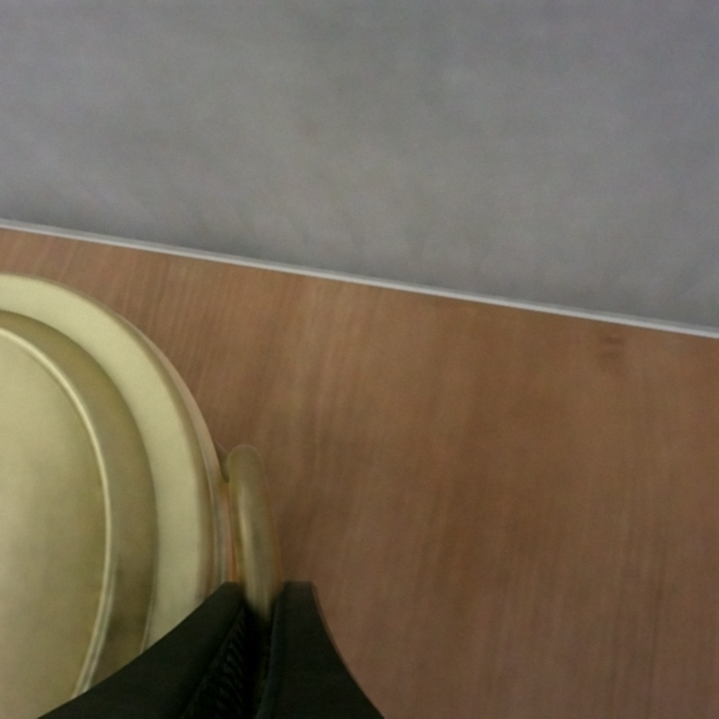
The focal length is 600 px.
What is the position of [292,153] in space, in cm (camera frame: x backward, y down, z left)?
(-20.1, -6.9, 2.3)

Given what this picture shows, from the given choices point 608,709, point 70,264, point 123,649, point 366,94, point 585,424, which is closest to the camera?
point 123,649

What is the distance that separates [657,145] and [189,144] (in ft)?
0.495

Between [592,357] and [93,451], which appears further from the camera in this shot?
[592,357]

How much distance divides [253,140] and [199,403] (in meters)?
0.118

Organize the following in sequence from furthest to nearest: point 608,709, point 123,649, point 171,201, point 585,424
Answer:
point 171,201, point 585,424, point 608,709, point 123,649

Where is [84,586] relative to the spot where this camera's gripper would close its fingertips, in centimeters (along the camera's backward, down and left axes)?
(-1.2, -0.1, 4.0)

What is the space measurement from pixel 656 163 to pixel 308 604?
14.6 cm

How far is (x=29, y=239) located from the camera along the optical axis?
1.036ft

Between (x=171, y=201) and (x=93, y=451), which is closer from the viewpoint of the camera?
(x=93, y=451)

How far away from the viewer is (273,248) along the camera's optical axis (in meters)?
0.272

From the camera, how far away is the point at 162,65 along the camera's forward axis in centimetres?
17.8

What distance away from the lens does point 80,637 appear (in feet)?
0.392

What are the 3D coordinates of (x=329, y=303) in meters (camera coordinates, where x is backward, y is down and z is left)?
(-0.270, -0.025, 0.014)

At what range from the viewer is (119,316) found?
154mm

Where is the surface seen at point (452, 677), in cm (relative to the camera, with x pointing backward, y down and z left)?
(-20.9, 11.1, -3.3)

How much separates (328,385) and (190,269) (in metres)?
0.094

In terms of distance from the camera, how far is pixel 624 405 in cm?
23.1

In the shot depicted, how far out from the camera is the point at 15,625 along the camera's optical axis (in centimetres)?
12.9

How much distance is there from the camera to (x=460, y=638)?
0.213 meters

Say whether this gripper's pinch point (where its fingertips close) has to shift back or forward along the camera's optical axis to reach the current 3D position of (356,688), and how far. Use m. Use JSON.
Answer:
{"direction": "back", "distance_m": 0.040}

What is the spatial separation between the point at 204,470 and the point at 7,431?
0.053 meters

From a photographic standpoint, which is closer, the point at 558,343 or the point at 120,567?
the point at 120,567

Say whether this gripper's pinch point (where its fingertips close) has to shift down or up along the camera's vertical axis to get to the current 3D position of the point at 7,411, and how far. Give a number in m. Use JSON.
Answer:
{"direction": "up", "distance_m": 0.036}

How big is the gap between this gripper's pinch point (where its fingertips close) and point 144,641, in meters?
0.030

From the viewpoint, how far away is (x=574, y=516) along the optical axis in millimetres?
220

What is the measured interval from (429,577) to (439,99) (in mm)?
163
